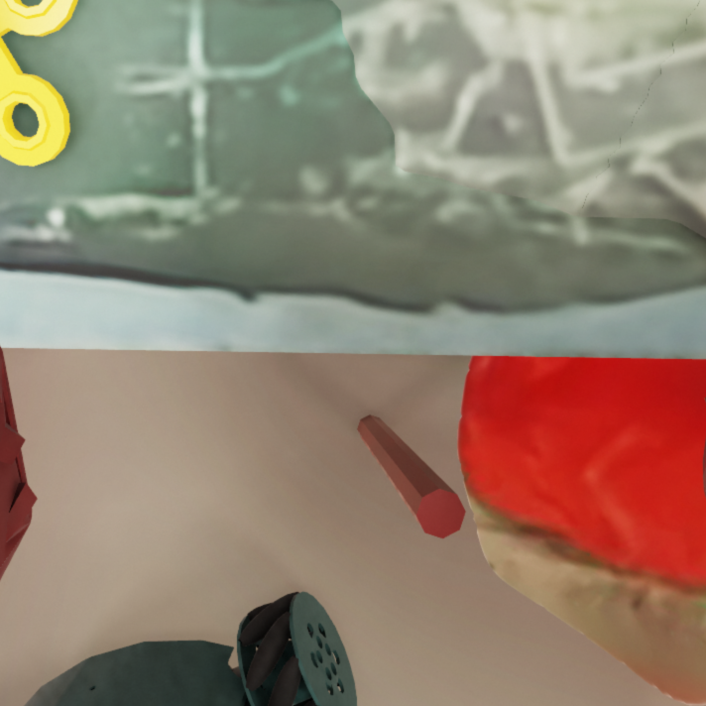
So how far away from us is the point at x=613, y=403 in this picture?
Maybe 41.4 centimetres.
What's the distance from my viewpoint to the point at x=450, y=509?
Approximately 54.2 centimetres.
From the camera, how far is the point at x=147, y=655?
That's 96.4 centimetres.
What is the distance between the point at x=147, y=655 and the point at x=14, y=139, measured point to point?
Close to 83.7 centimetres.
How far do you reckon the point at x=702, y=608 is from the point at x=613, y=403?
That's roughly 8.9 centimetres.
Which is at less depth: the point at x=396, y=12 or the point at x=563, y=516?
Closer: the point at x=396, y=12
